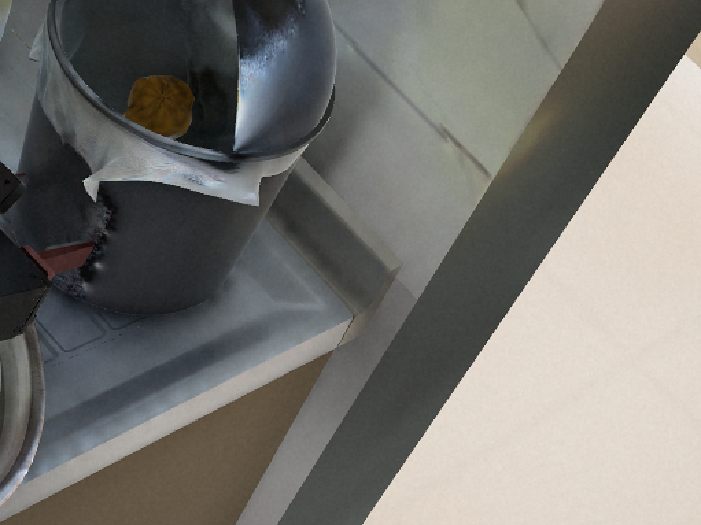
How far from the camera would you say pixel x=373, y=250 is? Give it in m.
1.29 m.
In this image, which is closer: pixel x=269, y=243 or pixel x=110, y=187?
Pixel x=110, y=187.
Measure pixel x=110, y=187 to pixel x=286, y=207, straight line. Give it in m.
0.22 m.
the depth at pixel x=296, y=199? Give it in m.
1.33 m.
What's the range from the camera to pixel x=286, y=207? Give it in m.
1.34 m.
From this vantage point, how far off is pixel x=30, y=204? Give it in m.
1.21 m.
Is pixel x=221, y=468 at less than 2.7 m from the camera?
Yes.
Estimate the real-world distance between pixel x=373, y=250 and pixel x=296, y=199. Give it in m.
0.08 m.
